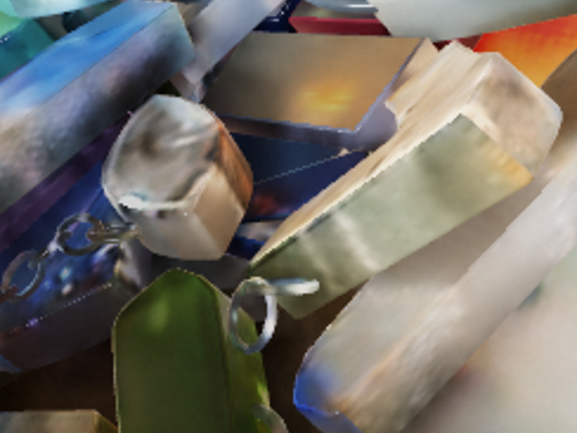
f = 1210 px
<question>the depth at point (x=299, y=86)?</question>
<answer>5.9 inches</answer>
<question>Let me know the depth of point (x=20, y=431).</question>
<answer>5.4 inches</answer>
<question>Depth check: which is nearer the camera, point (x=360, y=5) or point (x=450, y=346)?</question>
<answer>point (x=450, y=346)</answer>
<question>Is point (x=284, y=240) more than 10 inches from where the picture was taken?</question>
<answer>no</answer>
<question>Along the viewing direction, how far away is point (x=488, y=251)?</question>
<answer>4.6 inches</answer>
